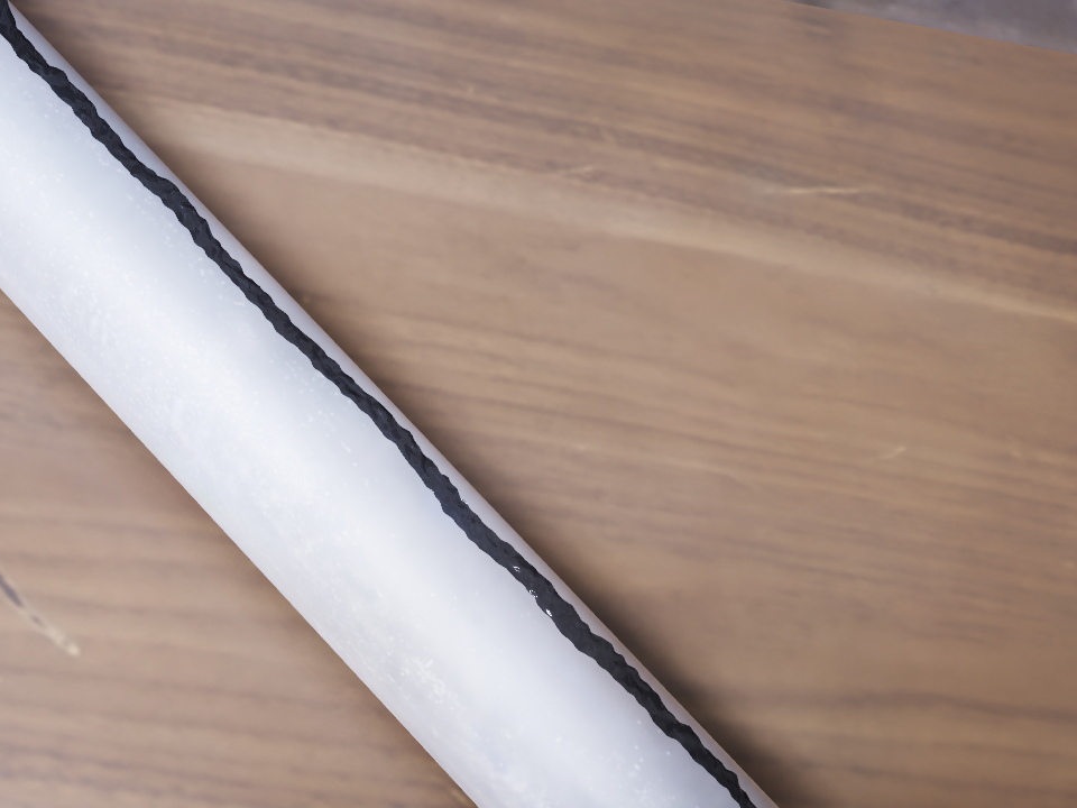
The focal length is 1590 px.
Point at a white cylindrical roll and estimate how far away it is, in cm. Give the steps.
Position in the image: (322, 519)
Edge pixels: (180, 483), (331, 338)
Size in pixels = sqrt((331 - 180)^2 + (483 - 338)^2) = 209 px
Real size ≈ 4.5 cm
Distance = focal length * real size / size in pixels = 1590 * 4.5 / 209 = 34.2 cm
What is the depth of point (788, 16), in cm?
43.0
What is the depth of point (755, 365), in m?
0.395
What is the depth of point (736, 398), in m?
0.392
